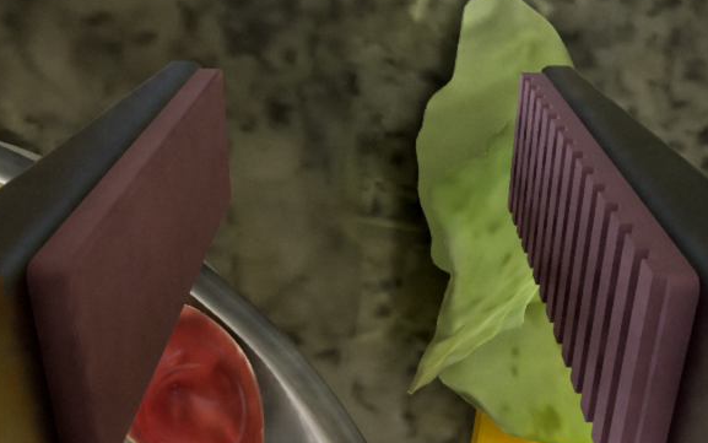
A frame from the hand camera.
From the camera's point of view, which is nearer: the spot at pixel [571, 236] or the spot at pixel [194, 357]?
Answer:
The spot at pixel [571, 236], I think.
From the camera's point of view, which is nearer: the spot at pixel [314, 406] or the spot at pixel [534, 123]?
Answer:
The spot at pixel [534, 123], I think.
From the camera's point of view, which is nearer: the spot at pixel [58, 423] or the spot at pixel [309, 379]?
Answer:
The spot at pixel [58, 423], I think.
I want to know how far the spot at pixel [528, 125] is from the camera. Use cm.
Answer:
Approximately 9.6 cm.
